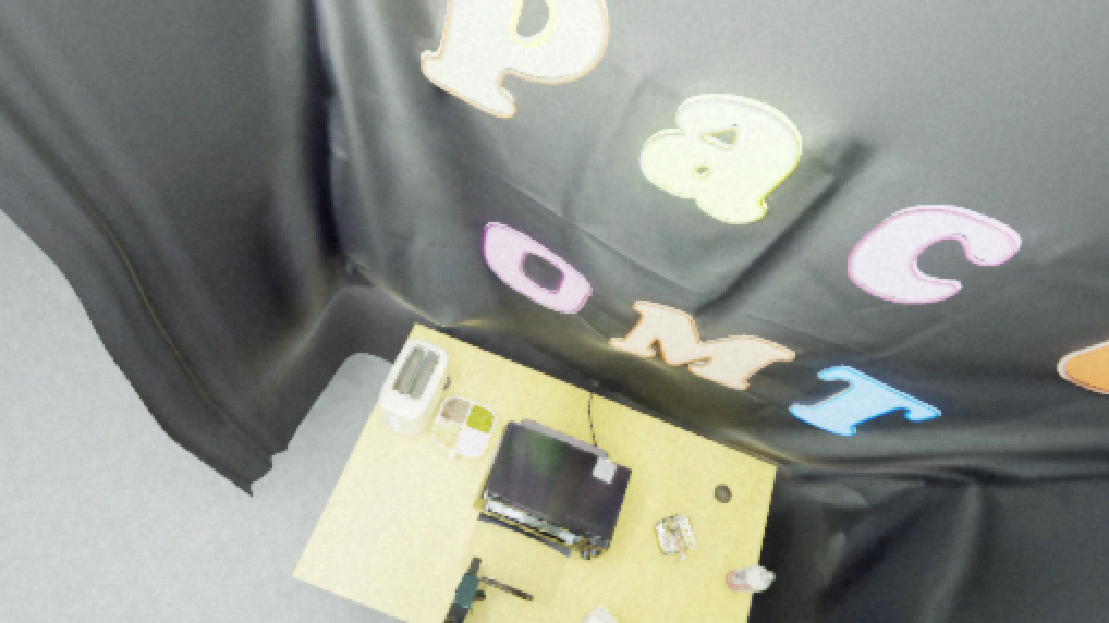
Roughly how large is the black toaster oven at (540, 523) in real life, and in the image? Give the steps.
True size ≈ 44.3 cm
Edge pixels: (513, 594), (575, 438)
Apparent size = √((575 − 513)² + (594 − 438)²) = 168 px
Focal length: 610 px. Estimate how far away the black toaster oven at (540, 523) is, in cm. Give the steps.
Distance from the camera = focal length × true size / apparent size = 610 × 44.3 / 168 = 160.9 cm
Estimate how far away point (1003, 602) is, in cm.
141.8
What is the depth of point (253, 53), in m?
1.09
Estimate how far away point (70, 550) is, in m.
2.20
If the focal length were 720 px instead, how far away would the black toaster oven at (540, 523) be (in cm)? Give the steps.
Distance from the camera = focal length × true size / apparent size = 720 × 44.3 / 168 = 189.9 cm
